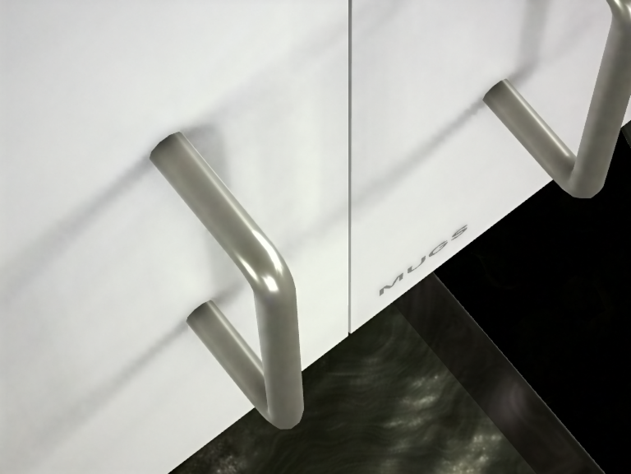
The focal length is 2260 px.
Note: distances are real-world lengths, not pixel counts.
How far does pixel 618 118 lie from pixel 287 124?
0.07 m

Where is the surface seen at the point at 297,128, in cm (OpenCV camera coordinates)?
(-0.4, -2.1, 44.3)

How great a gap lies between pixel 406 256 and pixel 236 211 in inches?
7.21

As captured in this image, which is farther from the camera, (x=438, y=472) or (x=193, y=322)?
(x=438, y=472)

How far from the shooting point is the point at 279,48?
0.40 m

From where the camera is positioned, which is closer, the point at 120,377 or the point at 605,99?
the point at 605,99

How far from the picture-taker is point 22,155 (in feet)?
1.20

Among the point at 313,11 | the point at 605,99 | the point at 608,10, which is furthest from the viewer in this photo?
the point at 608,10

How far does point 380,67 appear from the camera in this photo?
1.466 feet

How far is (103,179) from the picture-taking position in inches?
15.61

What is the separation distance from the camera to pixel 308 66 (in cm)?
41.9

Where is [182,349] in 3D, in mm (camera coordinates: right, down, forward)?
(-30, 25, 509)

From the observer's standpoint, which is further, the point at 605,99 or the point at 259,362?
the point at 259,362

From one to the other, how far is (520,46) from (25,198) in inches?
6.10

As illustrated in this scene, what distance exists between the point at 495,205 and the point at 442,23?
14.9 centimetres

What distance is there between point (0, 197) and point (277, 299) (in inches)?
2.16

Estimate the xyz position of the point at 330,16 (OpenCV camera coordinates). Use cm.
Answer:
(0.3, -4.0, 40.7)

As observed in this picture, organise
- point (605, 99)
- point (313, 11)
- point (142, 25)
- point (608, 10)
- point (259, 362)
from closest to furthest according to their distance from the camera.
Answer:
point (142, 25) → point (313, 11) → point (605, 99) → point (259, 362) → point (608, 10)

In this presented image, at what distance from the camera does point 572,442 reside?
41.48 inches

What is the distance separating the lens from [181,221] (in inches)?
17.36

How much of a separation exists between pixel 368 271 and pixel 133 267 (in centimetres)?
12.9

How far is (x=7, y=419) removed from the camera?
46.6cm

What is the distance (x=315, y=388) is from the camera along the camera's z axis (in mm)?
1064
